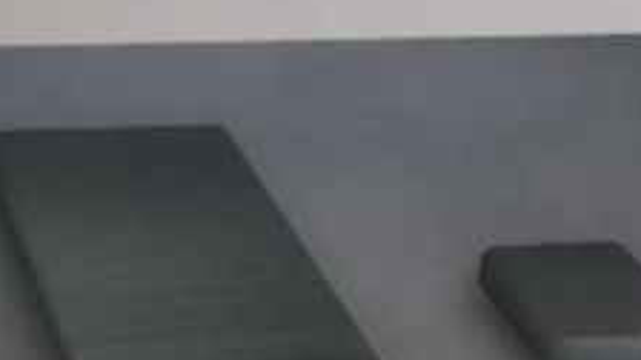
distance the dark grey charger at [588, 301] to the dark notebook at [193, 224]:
14.0 centimetres
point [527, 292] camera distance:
68.6 centimetres
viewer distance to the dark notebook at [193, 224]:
70.7 centimetres
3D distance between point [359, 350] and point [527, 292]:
7.5 centimetres
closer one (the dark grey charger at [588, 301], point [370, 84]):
the dark grey charger at [588, 301]
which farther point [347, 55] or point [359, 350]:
point [347, 55]
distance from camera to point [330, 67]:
89.2 centimetres
